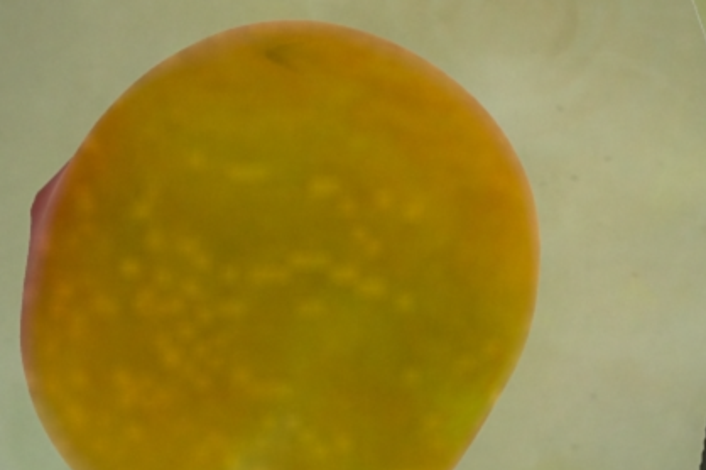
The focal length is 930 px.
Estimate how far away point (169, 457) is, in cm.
9.1
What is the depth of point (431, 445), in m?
0.097
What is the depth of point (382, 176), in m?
0.092
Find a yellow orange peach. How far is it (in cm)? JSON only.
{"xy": [208, 323], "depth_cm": 8.8}
